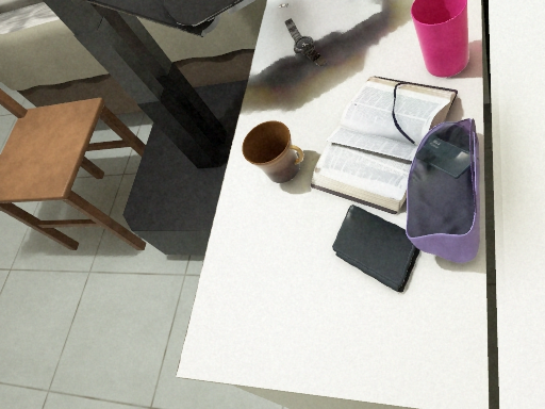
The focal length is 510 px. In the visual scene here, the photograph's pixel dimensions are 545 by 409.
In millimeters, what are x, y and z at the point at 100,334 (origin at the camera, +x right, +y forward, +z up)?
(-630, 1853, -478)

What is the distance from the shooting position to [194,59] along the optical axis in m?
1.821

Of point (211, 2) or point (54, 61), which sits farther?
point (54, 61)

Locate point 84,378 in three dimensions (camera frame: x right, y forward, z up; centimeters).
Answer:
(-66.5, 178.9, -61.6)

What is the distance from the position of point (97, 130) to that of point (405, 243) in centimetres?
202.7

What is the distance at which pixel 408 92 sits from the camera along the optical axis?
869mm

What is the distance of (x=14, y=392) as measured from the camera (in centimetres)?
188.1

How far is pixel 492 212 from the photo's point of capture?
59.32 inches

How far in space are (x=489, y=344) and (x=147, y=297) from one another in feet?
3.779

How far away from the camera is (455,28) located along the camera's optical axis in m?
0.791

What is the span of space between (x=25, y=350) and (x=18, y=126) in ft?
2.826

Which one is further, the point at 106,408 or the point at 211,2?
the point at 106,408

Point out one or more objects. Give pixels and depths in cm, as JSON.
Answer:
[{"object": "brown mug", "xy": [278, 150], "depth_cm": 93.9}, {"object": "purple bag", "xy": [455, 210], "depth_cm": 69.9}, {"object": "pink cup", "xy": [450, 52], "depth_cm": 83.3}, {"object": "black case", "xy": [361, 235], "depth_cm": 79.1}, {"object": "open book", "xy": [346, 170], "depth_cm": 85.2}, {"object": "silver wristwatch", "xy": [300, 47], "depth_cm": 106.0}]

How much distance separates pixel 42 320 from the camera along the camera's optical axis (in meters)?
1.999

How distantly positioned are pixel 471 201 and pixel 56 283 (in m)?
1.817

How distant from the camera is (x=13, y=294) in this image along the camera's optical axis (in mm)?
2131

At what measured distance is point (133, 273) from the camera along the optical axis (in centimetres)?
193.2
